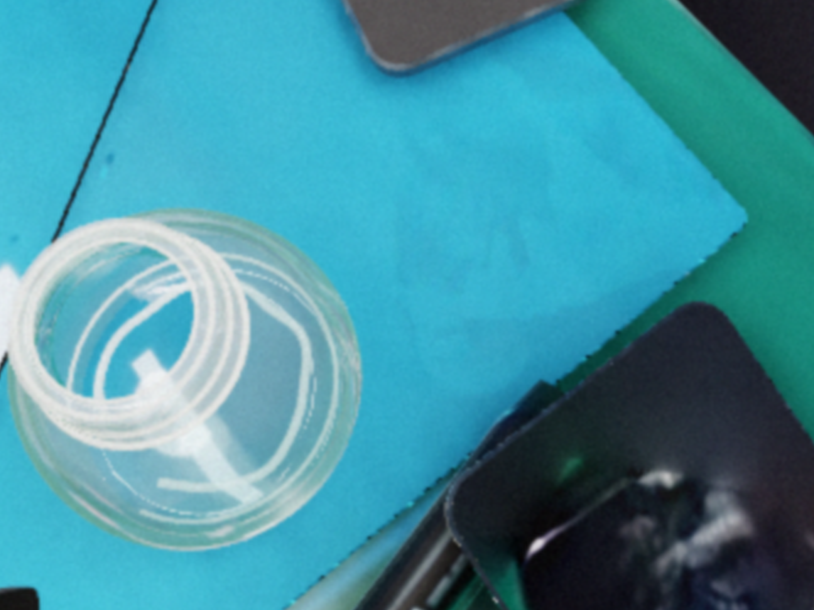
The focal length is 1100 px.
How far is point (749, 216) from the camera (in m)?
0.307
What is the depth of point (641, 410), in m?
0.264
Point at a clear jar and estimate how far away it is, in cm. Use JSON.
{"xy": [133, 398], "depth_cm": 20.5}
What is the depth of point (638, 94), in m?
0.320
